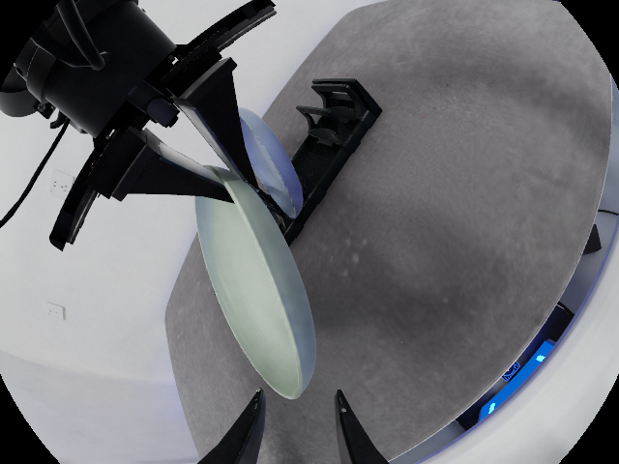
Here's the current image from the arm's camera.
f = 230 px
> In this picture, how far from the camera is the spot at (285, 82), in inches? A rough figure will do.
25 inches
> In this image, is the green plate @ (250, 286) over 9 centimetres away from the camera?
yep
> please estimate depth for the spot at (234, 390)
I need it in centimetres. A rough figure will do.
37 centimetres
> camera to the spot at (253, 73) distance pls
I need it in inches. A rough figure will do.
23 inches
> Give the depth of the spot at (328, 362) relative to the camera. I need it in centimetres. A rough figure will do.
27 centimetres
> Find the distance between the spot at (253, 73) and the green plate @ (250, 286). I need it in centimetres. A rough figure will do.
64 centimetres
